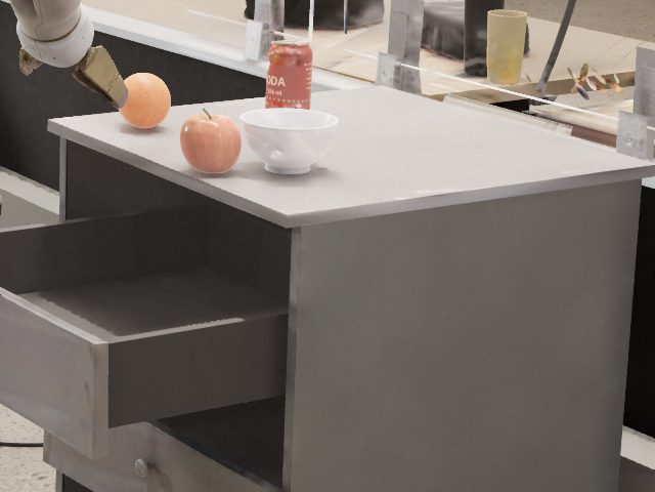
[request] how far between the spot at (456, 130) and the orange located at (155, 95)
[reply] About 0.44m, straight-line.
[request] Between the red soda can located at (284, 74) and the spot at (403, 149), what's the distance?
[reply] Close to 0.21m.
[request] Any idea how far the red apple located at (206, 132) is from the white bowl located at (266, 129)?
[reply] Just about 0.08m.
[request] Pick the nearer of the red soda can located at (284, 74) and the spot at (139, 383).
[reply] The spot at (139, 383) is closer.
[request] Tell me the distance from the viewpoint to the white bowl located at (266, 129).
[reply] I'd say 2.96m.
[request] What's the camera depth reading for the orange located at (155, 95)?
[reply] Around 3.20m.
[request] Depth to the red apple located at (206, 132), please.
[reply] About 2.96m from the camera.
